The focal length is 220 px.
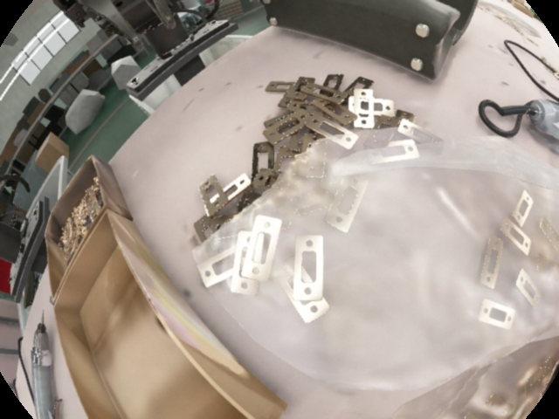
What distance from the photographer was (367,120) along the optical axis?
0.15m

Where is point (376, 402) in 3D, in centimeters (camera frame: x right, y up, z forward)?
(5.3, -10.5, 8.0)

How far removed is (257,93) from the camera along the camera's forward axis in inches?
7.75

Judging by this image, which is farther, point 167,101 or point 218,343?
point 167,101

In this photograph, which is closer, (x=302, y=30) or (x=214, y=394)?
(x=214, y=394)

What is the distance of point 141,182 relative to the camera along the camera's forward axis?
0.19 metres

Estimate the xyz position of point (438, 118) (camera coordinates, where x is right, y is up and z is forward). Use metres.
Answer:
(0.132, 0.075, 0.140)

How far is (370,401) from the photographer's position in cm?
8.1

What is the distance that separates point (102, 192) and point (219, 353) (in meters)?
0.16

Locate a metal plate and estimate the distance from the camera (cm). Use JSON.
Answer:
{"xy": [255, 169], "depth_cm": 15.4}

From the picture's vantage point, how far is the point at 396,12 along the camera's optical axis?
0.12 meters

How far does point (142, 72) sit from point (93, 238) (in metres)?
0.29

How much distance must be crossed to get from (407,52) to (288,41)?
16.3 centimetres

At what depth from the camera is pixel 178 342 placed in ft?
0.26

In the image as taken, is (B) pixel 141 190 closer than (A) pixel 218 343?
No

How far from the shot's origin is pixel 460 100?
14.2 cm

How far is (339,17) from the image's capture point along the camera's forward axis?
0.16 meters

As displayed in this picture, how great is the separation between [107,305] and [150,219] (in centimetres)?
8.5
